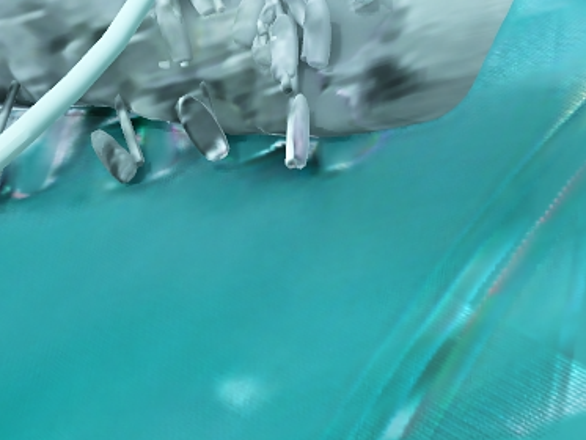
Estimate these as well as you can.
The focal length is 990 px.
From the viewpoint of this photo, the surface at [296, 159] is 471 millimeters away.
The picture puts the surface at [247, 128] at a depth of 492 millimeters.
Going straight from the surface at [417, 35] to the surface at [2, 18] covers 221 millimeters.
